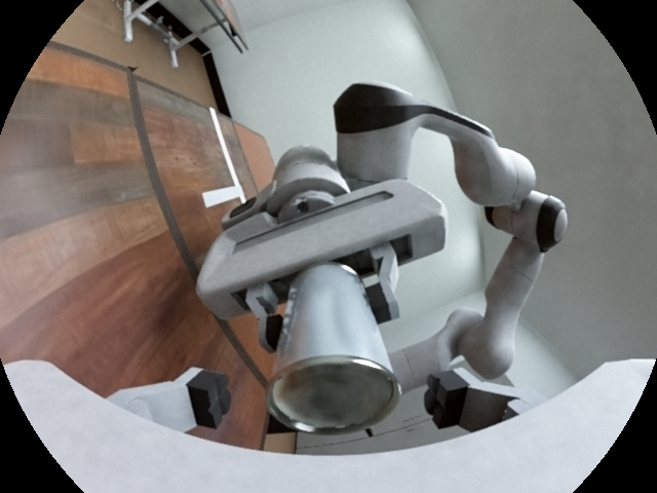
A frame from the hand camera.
extra depth of pixel x=354, y=442 over pixel x=139, y=439: 140cm
extra depth of pixel x=427, y=370 over the silver can at pixel x=330, y=397: 37cm
extra depth of pixel x=145, y=210 over pixel x=105, y=251: 7cm
extra depth of pixel x=190, y=329 over pixel x=368, y=239: 10cm
